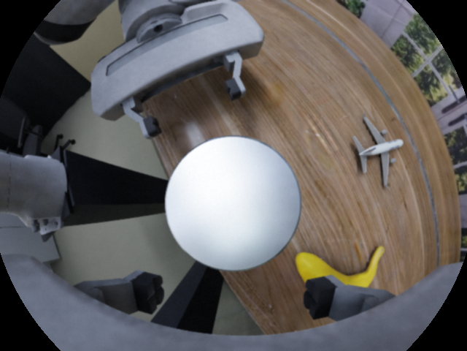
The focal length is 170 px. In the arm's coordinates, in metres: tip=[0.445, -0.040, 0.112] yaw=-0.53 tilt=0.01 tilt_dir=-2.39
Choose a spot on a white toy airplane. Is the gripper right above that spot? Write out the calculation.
White toy airplane: pixel (381, 150)
Where the gripper would land: (237, 236)
Error right in the picture ≈ 0.240 m
Error up in the picture ≈ 0.123 m
Picture right, in the arm's axes = (cos(yaw), sin(yaw)) = (cos(-0.53), sin(-0.53)) = (0.863, -0.506)
Picture up, in the arm's axes = (-sin(yaw), cos(yaw)) = (0.506, 0.863)
Move = error right × picture right + error up × picture up = 0.240 × (0.863, -0.506) + 0.123 × (0.506, 0.863) = (0.269, -0.015) m
Goal = tip + move = (0.445, -0.040) + (0.269, -0.015) = (0.714, -0.055) m
Length of the move = √(0.269² + (-0.015)²) = 0.269 m
Lined up (within 0.02 m)? 0.269 ≥ 0.02, so no
